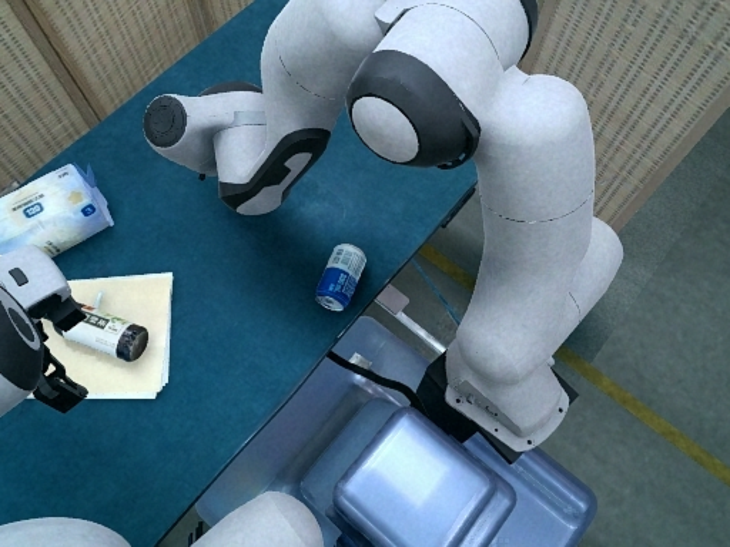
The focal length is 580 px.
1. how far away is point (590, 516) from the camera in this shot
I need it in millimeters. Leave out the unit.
1280
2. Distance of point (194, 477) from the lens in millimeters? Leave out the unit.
954
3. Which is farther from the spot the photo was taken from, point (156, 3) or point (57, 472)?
point (156, 3)
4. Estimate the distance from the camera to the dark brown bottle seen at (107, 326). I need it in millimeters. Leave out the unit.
982
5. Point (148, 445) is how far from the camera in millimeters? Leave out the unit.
973
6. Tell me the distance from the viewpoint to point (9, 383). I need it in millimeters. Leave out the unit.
423
